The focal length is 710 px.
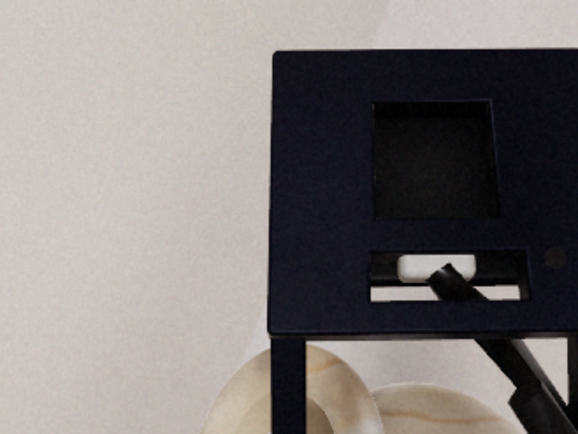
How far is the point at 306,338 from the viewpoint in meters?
0.091

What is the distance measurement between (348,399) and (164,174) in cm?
65.4

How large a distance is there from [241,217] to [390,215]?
788mm

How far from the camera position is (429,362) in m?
0.409

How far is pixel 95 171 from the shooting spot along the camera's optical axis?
0.765 m

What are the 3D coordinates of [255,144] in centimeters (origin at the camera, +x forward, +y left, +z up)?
(86.9, 4.0, 8.6)

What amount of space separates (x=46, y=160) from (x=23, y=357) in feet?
0.712

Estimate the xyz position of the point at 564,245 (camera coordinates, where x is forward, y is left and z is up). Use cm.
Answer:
(9.3, -3.7, -0.4)

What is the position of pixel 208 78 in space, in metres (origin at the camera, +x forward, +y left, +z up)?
(0.811, 0.090, 0.155)

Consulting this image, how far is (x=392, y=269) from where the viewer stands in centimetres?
9.7

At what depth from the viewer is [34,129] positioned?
2.359ft

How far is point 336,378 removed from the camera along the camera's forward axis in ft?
0.618

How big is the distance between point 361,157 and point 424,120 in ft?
0.046

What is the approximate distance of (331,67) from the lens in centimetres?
10.4

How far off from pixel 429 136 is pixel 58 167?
27.09 inches

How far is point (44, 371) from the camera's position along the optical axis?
0.790 metres

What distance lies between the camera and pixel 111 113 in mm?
759
